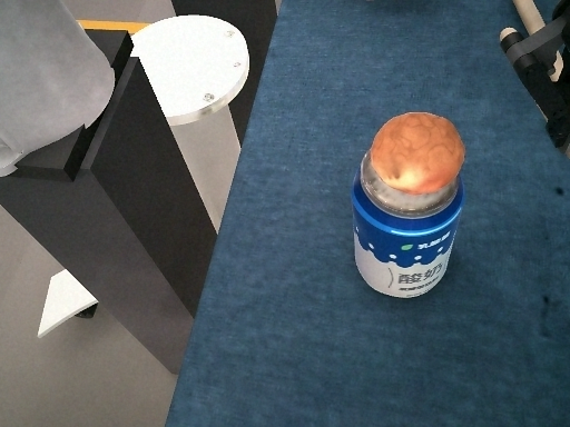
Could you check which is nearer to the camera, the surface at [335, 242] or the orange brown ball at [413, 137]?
the orange brown ball at [413, 137]

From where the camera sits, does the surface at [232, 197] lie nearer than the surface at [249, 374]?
no

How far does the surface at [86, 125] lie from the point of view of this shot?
0.502 metres

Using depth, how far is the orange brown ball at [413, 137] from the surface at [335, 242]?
0.158 metres

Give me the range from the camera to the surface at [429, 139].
0.284 metres

